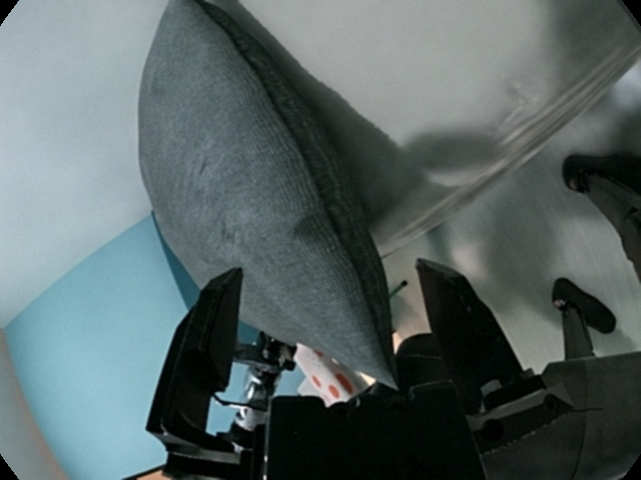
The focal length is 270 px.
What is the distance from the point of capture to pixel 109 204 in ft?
3.643

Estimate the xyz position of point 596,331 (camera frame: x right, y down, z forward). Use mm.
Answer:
(653, 217, 355)

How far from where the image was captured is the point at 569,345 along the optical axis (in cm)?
33.5

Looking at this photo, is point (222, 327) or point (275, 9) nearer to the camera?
point (222, 327)

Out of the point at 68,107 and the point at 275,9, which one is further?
the point at 68,107

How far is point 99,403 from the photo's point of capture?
100.5 cm

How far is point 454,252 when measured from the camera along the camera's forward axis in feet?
2.420

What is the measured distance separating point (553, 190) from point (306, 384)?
1.299 metres

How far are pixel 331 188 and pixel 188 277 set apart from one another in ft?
4.500

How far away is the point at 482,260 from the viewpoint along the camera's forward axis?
0.646 meters

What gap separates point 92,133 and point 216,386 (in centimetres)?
119.2

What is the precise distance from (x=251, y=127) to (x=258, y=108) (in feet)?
0.055

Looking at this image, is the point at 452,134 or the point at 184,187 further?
the point at 184,187

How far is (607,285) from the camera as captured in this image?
12.28 inches

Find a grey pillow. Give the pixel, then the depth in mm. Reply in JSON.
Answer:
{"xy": [278, 205], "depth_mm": 133}

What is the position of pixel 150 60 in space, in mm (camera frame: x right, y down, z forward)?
(-174, -184, 189)

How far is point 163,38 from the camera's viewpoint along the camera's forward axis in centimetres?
17.7

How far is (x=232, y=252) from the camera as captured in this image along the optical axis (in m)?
0.150
